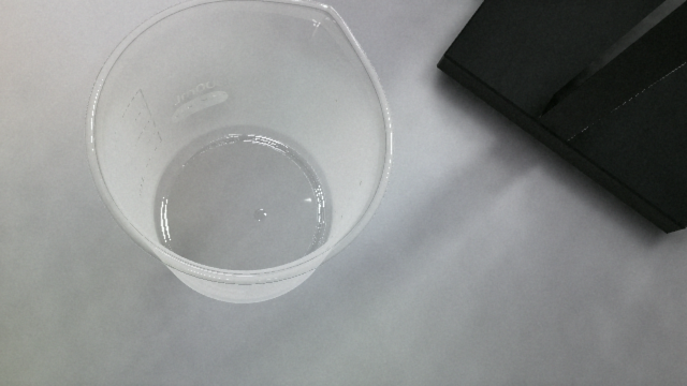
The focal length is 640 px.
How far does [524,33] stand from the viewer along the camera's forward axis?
288 mm

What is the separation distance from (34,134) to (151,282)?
78 mm

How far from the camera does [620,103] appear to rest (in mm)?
237

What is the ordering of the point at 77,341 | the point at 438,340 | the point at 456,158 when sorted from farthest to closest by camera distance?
1. the point at 456,158
2. the point at 438,340
3. the point at 77,341

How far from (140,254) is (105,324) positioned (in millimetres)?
30

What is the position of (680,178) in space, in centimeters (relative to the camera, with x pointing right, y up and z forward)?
(14.9, 0.6, 28.2)

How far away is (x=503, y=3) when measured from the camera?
29.0 cm

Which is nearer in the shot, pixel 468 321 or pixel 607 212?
pixel 468 321

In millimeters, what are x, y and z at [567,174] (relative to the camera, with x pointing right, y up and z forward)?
(102, 9, 292)

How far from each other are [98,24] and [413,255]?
0.555ft

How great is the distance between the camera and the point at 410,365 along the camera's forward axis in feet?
0.855

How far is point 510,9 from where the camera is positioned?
29.0 centimetres

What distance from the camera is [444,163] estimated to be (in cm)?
28.4

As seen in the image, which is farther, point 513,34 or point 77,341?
point 513,34

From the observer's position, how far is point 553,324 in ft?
0.897

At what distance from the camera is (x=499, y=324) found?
27.0cm
